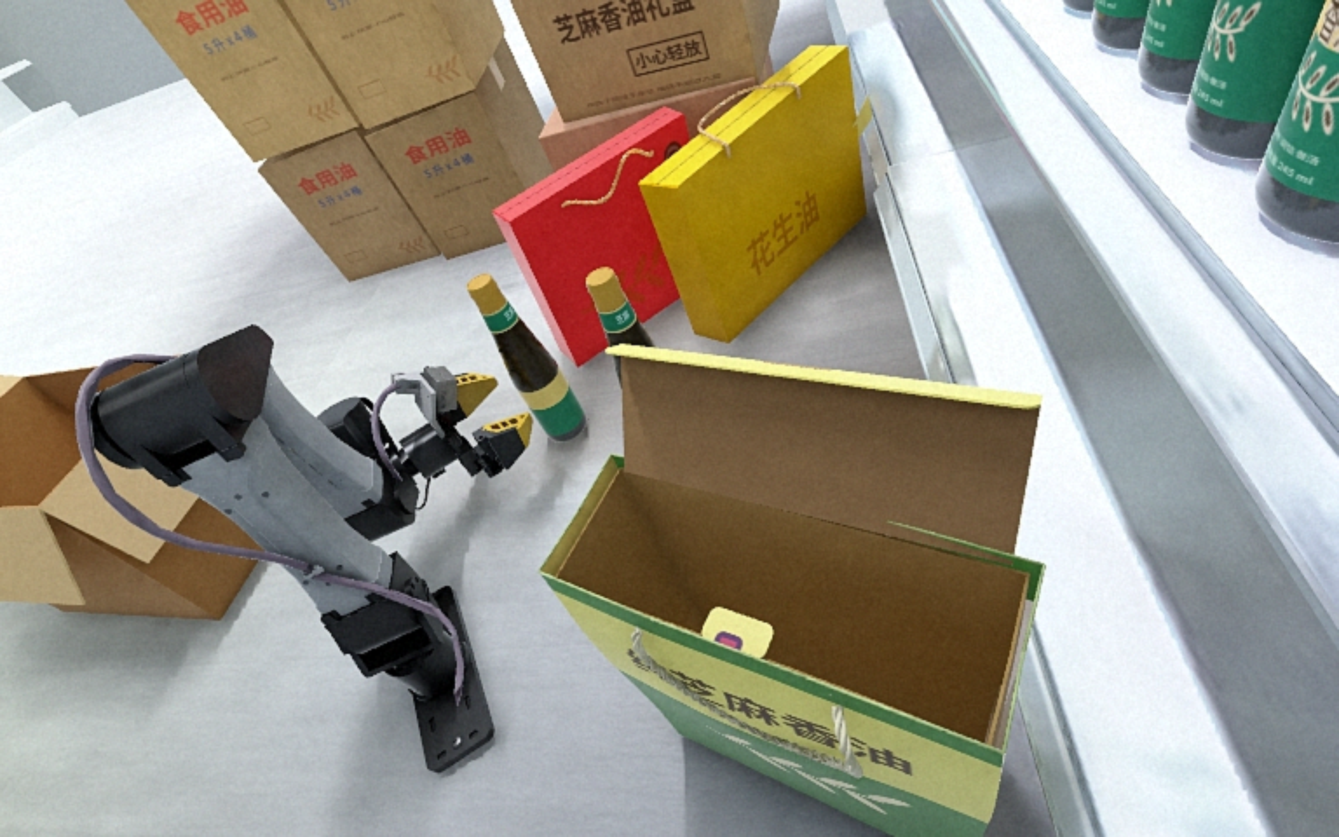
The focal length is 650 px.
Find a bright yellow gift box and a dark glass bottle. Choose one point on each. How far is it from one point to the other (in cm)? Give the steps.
Bright yellow gift box: pixel (713, 232), depth ~ 83.0 cm
Dark glass bottle: pixel (523, 363), depth ~ 79.2 cm
Difference across the image ~ 29.2 cm
Depth difference = 83.0 - 79.2 = 3.8 cm
Straight-line distance = sqrt(difference across the image**2 + depth difference**2) = sqrt(29.2**2 + 3.8**2) = 29.4 cm
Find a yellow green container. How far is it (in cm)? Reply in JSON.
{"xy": [710, 701], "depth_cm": 40.5}
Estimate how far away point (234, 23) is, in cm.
105.3
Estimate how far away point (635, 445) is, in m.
0.42
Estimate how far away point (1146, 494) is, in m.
0.49
